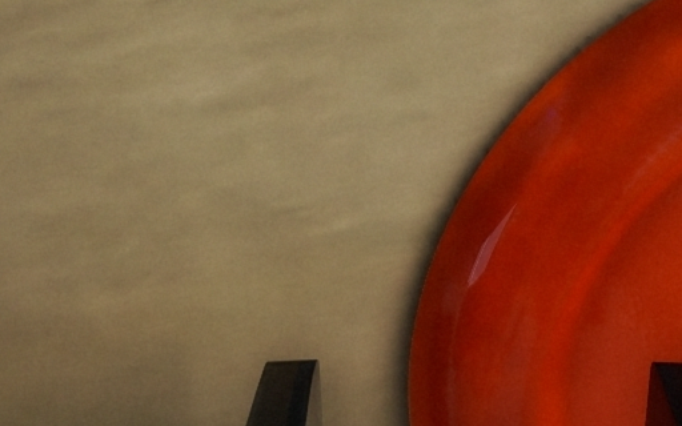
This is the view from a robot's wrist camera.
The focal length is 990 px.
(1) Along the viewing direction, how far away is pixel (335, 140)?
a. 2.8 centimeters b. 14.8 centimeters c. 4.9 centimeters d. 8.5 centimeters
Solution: b. 14.8 centimeters
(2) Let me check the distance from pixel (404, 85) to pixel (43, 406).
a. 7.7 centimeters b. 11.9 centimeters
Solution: a. 7.7 centimeters
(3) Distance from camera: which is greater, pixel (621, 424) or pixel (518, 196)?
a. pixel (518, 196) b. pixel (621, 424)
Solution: b. pixel (621, 424)
